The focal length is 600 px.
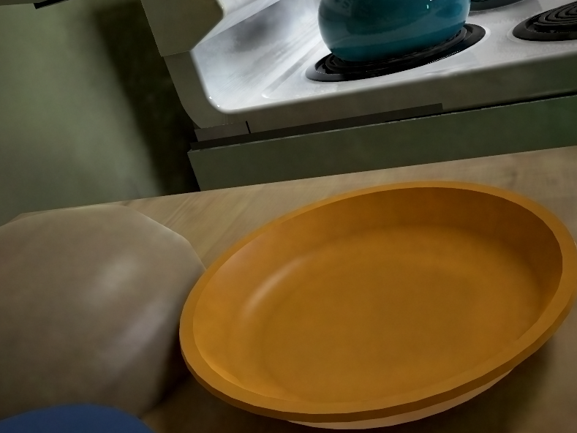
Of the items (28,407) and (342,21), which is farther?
(342,21)

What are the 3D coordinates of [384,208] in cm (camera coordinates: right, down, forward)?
(5.6, -0.5, 35.1)

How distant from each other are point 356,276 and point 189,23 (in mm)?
469

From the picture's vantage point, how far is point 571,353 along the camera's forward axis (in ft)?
0.789

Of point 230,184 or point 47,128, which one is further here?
point 230,184

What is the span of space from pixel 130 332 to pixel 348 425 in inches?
4.51

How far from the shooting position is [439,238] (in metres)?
0.330

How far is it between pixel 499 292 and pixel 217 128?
1.730 ft

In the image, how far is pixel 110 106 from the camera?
749 millimetres

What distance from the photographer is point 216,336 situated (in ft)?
0.944

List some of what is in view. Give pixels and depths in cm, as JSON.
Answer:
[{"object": "orange bowl", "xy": [322, 339], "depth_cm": 28.7}]

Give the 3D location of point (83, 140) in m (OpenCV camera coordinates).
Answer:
(-0.235, -0.087, 0.701)

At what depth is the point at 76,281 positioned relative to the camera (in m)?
0.283

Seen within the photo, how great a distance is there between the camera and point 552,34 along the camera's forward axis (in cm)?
65.7

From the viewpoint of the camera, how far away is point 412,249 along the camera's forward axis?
336 millimetres

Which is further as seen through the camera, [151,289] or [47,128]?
[47,128]

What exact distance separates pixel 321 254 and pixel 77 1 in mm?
527

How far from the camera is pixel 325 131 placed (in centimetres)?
70.5
